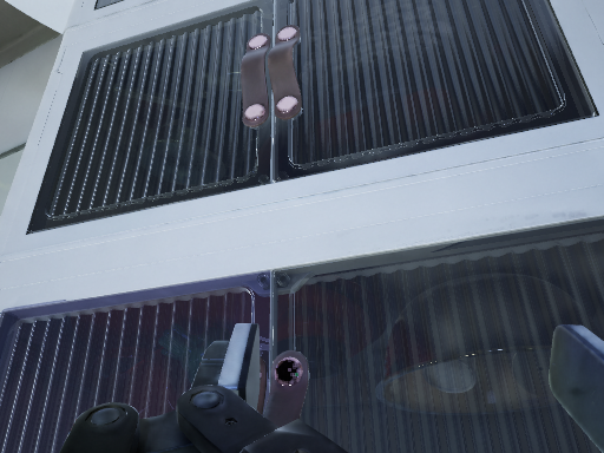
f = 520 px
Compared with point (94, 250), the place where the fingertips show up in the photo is lower.
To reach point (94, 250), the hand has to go left.
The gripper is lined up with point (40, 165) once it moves 0.238 m to the left and 0.022 m up.
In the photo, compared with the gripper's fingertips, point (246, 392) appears lower.
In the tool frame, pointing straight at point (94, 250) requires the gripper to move down.
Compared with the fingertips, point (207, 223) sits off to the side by 0.088 m to the left.
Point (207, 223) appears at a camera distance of 0.340 m.
